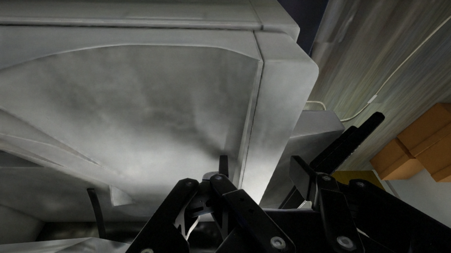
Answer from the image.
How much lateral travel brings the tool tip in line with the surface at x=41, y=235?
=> 36.0cm to the left.
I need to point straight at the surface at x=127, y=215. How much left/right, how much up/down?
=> 20.1cm to the left; 15.4cm down.
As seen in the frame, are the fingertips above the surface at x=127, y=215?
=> Yes.
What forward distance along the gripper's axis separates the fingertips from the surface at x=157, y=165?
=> 0.5cm.
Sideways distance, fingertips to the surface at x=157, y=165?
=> 9.6cm to the left.
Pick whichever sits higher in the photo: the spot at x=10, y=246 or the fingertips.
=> The fingertips.
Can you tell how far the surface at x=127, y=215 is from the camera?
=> 31.1cm.
